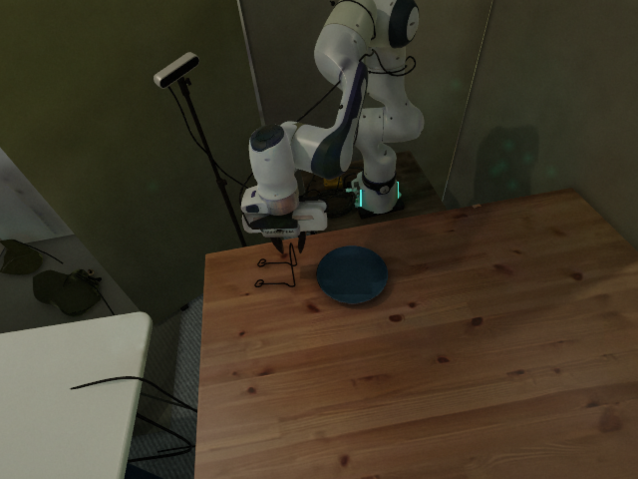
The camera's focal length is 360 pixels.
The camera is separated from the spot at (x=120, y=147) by 47.8 in.
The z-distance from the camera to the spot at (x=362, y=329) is 35.9 in.
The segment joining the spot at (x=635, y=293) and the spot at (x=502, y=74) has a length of 35.4 in.
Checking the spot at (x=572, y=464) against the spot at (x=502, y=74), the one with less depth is the spot at (x=572, y=464).
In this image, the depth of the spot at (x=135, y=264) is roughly 59.5 in.
